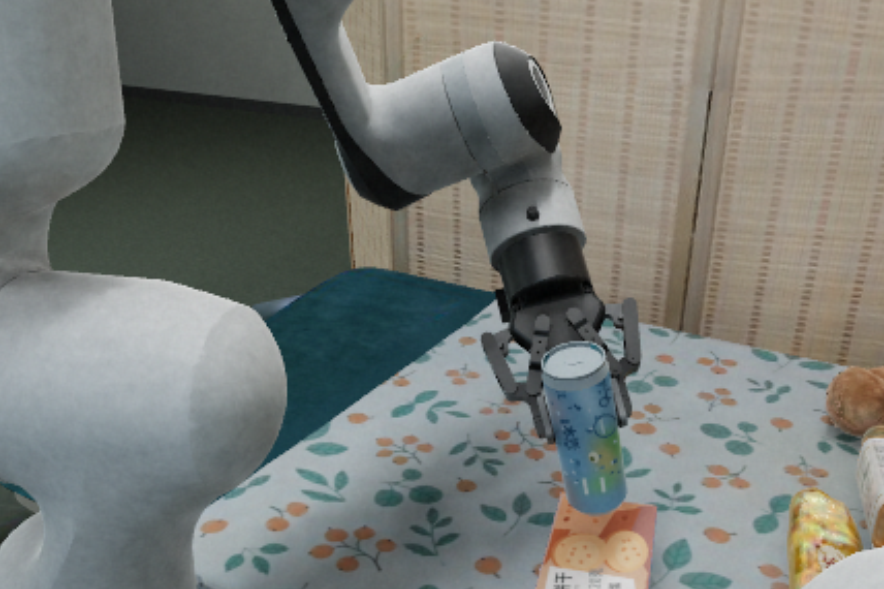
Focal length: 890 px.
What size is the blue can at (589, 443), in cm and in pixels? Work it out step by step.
Actual size ~ 15.1 cm
Edge pixels: (569, 343), (603, 514)
Size in the image = sqrt((603 - 569)**2 + (514 - 343)**2) = 174 px
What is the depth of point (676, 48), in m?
1.249
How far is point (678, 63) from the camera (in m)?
1.257
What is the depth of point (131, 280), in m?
0.432
